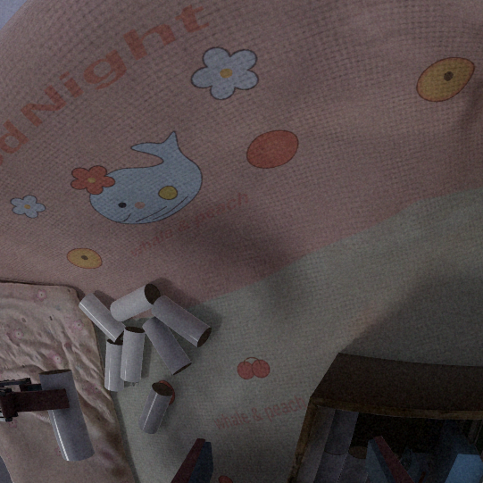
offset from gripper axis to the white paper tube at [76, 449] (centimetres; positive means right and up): -22, -11
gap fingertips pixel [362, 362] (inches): 11
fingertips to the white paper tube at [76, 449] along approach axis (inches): 4
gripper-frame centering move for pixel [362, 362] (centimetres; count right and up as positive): 11, -5
